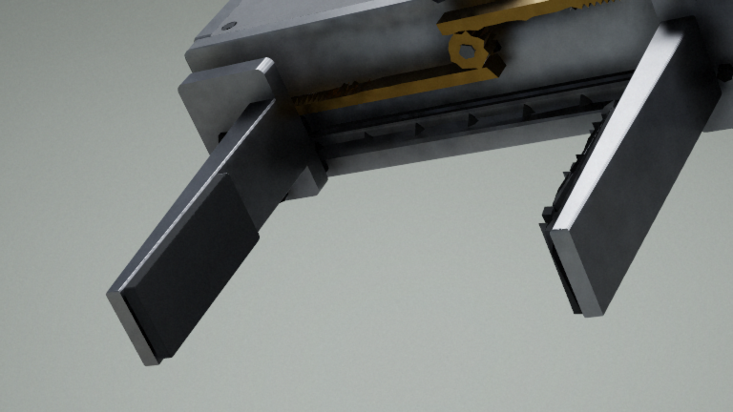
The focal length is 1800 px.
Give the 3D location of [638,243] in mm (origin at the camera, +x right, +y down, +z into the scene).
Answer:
(53, 7, 354)

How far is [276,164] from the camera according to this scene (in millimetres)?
442

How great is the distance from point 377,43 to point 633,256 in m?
0.116

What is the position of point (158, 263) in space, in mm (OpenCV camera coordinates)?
(-45, 13, 392)

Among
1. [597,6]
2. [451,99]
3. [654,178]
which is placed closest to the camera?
[654,178]

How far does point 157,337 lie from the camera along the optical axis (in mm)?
389

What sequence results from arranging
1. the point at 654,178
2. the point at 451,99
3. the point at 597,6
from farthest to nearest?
1. the point at 451,99
2. the point at 597,6
3. the point at 654,178

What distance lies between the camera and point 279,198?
0.441 meters

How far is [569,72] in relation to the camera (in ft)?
1.398

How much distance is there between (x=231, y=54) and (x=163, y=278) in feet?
0.290

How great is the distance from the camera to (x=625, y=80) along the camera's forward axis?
0.415 metres

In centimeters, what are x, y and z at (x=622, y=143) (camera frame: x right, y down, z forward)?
(5.0, -1.2, 35.3)

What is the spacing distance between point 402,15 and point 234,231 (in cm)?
6.8

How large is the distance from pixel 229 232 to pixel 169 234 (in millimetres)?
20

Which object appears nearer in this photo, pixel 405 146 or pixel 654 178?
pixel 654 178

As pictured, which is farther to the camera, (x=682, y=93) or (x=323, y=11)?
(x=323, y=11)

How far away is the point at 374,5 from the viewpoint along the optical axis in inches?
17.29

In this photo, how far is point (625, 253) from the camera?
0.349m

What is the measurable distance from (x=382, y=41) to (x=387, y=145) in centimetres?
2.7

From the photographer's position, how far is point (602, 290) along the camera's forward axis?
13.34 inches

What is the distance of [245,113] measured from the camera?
44.5 centimetres

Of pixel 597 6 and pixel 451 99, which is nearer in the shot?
pixel 597 6

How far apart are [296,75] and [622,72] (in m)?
0.087
